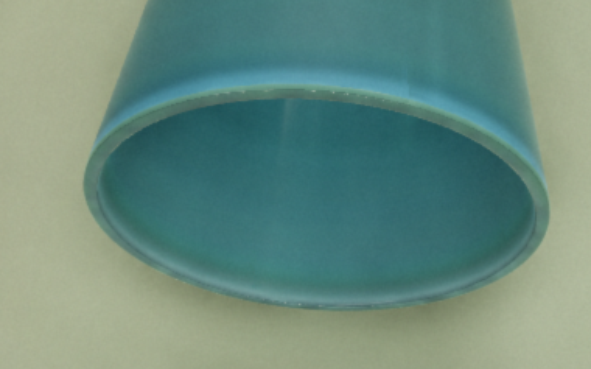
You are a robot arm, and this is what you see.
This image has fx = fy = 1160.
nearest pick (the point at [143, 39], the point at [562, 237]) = The point at [143, 39].
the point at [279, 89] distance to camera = 16.3 centimetres.
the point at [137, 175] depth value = 21.2 centimetres.
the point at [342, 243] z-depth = 23.2 centimetres.
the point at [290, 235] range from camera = 23.2 centimetres.
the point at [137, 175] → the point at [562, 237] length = 8.6 centimetres.
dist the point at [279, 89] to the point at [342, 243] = 7.4 centimetres.
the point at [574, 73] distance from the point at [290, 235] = 7.0 centimetres.
